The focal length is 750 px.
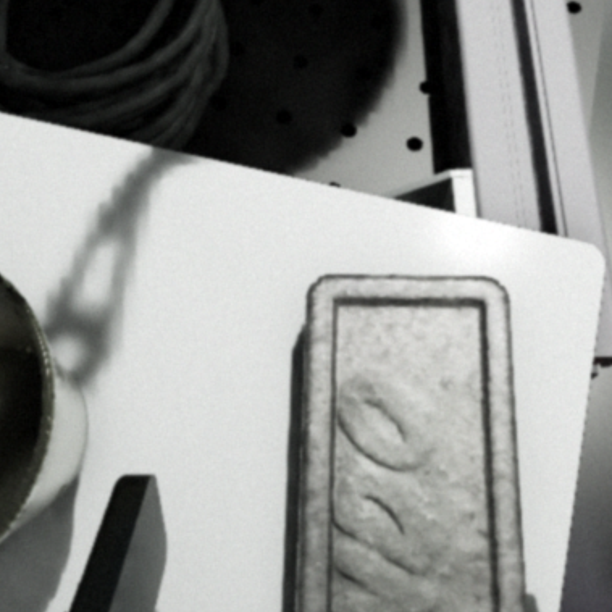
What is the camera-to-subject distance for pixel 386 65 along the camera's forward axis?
0.284 metres

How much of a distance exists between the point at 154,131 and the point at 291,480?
0.432ft

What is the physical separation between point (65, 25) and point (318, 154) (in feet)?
0.386

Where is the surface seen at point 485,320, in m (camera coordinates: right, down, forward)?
(0.044, 0.003, 0.182)

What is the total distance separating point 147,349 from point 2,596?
70 millimetres

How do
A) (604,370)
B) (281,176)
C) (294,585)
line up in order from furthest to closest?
(604,370) > (281,176) > (294,585)

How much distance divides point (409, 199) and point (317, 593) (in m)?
0.124

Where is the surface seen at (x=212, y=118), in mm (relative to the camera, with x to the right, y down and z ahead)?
(-36, -71, 281)

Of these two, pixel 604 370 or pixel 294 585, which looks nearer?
pixel 294 585

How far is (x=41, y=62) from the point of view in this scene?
11.45 inches

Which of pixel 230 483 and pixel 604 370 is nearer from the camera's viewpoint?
pixel 230 483

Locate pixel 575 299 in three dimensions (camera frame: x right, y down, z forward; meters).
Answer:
(0.077, -0.002, 0.210)

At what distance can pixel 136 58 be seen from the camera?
11.40 inches

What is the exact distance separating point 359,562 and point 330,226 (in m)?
0.092

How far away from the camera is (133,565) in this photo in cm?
12.5

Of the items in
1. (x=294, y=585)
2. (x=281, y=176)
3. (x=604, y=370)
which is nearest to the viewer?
(x=294, y=585)

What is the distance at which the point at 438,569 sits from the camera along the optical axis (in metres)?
0.172

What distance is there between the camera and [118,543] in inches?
4.87

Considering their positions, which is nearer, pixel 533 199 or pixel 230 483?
pixel 230 483

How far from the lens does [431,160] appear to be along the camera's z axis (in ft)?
0.893

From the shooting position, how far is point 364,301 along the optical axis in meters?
0.185

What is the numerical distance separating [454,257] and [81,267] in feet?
0.355

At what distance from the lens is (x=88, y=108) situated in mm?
265
